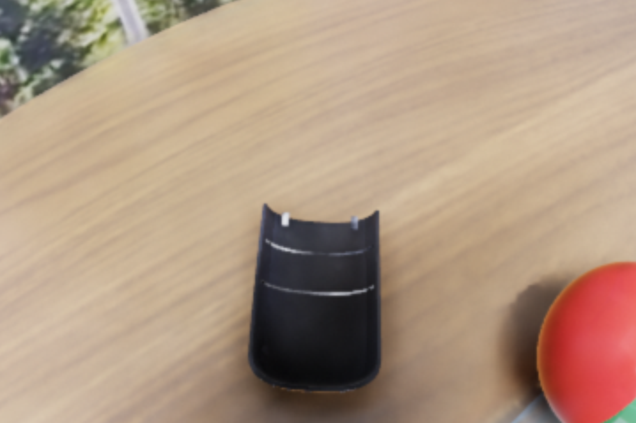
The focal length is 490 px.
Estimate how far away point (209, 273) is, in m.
0.174
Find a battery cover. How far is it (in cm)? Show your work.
Location: (298, 303)
Edges: (253, 295), (380, 303)
Size in the image = √((380 - 253)² + (303 - 295)²) = 127 px
Real size ≈ 4.1 cm
Distance = focal length × real size / size in the image = 490 × 4.1 / 127 = 15.8 cm
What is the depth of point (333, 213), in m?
0.187
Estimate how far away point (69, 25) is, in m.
0.207
